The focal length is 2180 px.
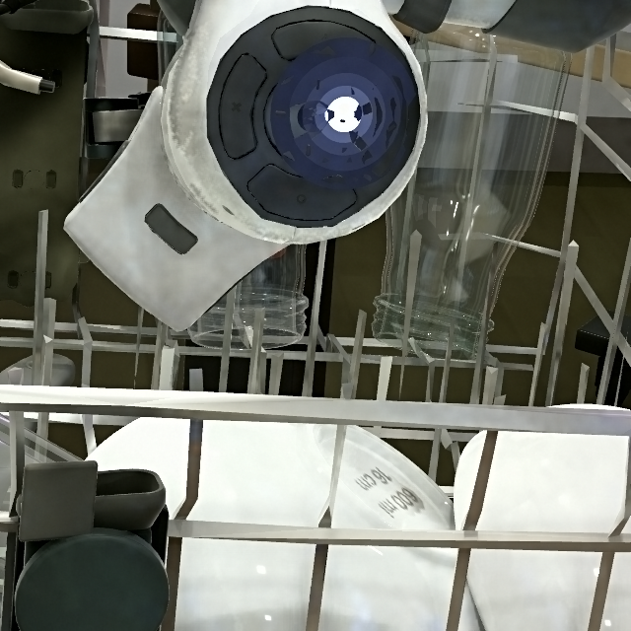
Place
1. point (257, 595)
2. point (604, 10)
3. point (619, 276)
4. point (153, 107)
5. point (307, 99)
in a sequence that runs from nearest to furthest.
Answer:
point (257, 595) → point (307, 99) → point (604, 10) → point (153, 107) → point (619, 276)

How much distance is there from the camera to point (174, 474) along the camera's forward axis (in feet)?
2.190

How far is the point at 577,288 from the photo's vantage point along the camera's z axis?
9.015ft

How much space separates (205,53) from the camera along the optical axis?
0.695 metres

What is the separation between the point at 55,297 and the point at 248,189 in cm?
40.5

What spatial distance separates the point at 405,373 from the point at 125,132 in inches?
61.41

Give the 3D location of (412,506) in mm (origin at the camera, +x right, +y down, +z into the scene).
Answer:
(31, 62, 707)

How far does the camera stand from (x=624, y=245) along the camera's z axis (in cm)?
290.1

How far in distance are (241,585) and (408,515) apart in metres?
0.077

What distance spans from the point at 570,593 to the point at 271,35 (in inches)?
7.75

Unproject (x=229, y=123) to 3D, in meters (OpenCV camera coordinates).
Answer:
(-0.027, -0.061, 0.688)

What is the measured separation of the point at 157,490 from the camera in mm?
575

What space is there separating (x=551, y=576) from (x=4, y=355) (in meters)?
1.811

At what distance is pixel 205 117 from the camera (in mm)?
691

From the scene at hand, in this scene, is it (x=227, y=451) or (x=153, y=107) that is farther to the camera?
(x=153, y=107)

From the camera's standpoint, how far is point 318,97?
68.7 centimetres

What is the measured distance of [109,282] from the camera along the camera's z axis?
8.691 ft

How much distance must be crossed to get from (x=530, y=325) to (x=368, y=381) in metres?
0.278

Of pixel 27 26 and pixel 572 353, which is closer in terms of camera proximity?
pixel 27 26

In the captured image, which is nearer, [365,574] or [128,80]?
[365,574]

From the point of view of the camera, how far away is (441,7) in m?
0.741

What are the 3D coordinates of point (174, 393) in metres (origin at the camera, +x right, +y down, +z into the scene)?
(-0.037, 0.021, 0.571)

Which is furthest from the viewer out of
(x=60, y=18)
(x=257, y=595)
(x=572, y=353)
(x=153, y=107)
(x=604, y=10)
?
(x=572, y=353)
